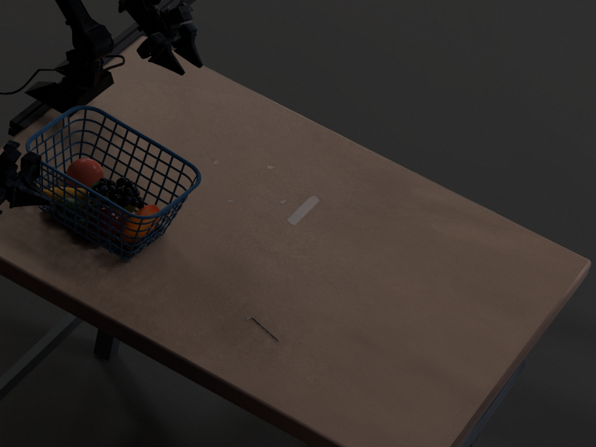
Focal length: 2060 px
The blue plastic basket at (160, 213) lies at roughly 4.29 meters from the camera.
Given the tape strip at (299, 213) and the surface at (82, 350), the farther one from the lens is the surface at (82, 350).
Of the surface at (548, 353) and the black grapes at (135, 200), the lower depth value goes to the black grapes at (135, 200).
The distance between the lens and the surface at (149, 365) is 5.56 meters.
In this image, the depth of the surface at (297, 312) is roughly 4.41 meters.
The distance from the camera to the surface at (8, 283) is 5.69 meters.
The camera sees the surface at (60, 408) at a depth of 5.37 meters.
